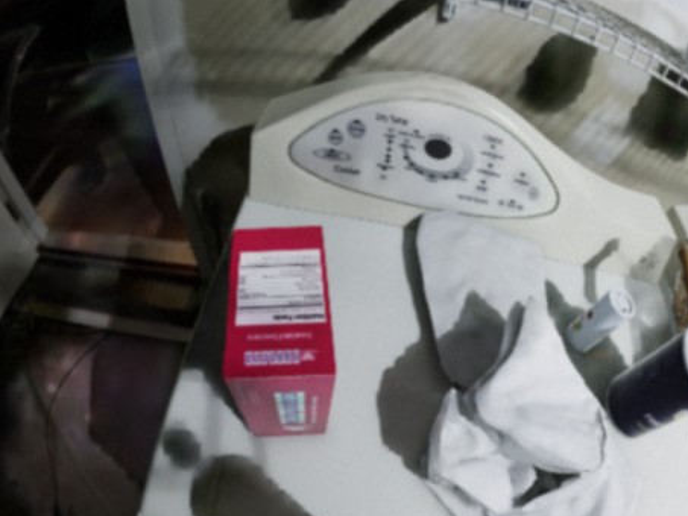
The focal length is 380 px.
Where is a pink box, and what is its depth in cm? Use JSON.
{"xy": [289, 263], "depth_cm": 26.1}
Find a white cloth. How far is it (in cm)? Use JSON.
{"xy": [538, 478], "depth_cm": 28.8}
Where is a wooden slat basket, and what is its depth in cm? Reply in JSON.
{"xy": [684, 317], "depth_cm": 37.2}
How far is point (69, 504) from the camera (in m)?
0.98
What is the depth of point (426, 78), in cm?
39.8
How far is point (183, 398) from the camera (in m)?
0.34
